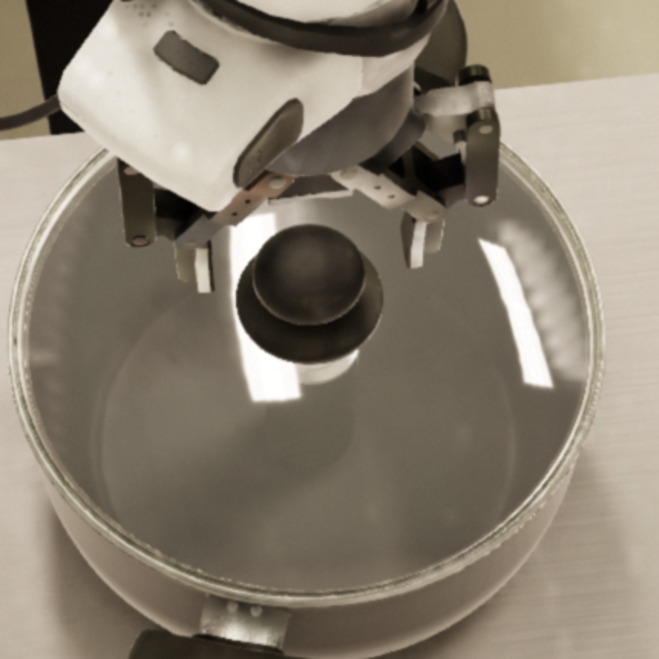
### please estimate depth for the surface at (589,524)
Tell me briefly.
98.6 centimeters.

### please estimate depth for the surface at (652,363)
Tell me briefly.
102.5 centimeters.

### please estimate depth for the surface at (569,618)
Tell me briefly.
96.5 centimeters.

### please estimate depth for the surface at (629,451)
Tell me briefly.
100.3 centimeters.

